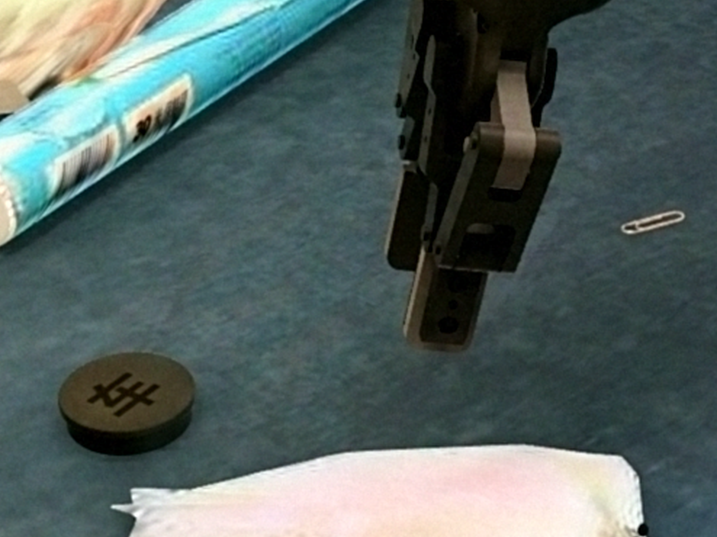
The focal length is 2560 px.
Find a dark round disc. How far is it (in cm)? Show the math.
Pixel: (126, 392)
Endpoints: (58, 403), (193, 403)
Span in the image = 193 - 58 = 135 px
True span ~ 5.2 cm
Depth = focal length * true span / span in the image = 2560 * 5.2 / 135 = 98.6 cm
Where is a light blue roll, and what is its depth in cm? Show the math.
Pixel: (234, 37)
Endpoints: (148, 29), (201, 108)
Span in the image = sqrt((201 - 148)**2 + (108 - 29)**2) = 95 px
True span ~ 4.4 cm
Depth = focal length * true span / span in the image = 2560 * 4.4 / 95 = 118.6 cm
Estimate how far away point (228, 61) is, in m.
1.175
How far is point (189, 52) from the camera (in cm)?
116.0
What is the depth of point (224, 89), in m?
1.182
